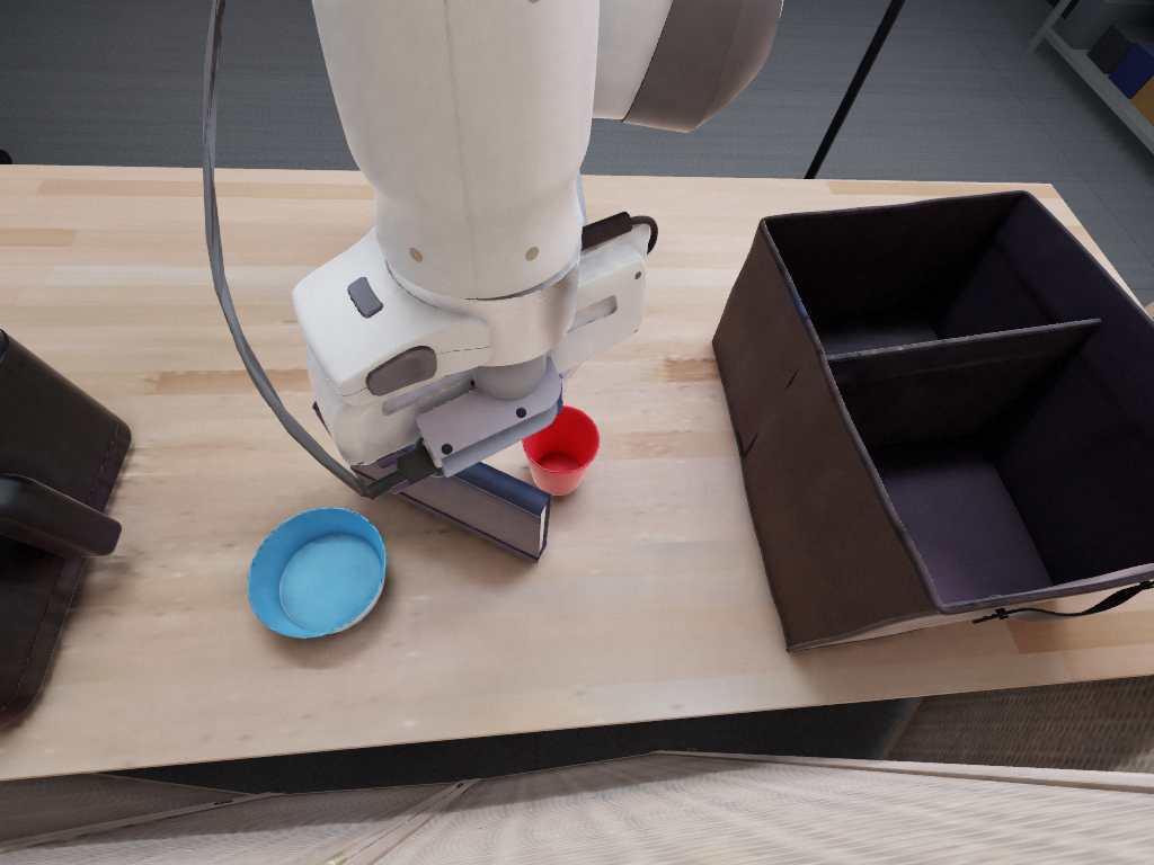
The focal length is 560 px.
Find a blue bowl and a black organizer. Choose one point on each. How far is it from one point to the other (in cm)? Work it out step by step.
Blue bowl: at (294, 588), depth: about 53.1 cm
Black organizer: at (955, 481), depth: about 64.7 cm
Offset across the image: about 71.4 cm
Depth offset = 64.7 - 53.1 = 11.6 cm
Total distance = sqrt(offset across the image^2 + depth offset^2) = sqrt(71.4^2 + 11.6^2) = 72.3 cm
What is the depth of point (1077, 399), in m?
0.563
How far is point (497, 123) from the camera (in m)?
0.161
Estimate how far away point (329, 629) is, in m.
0.516
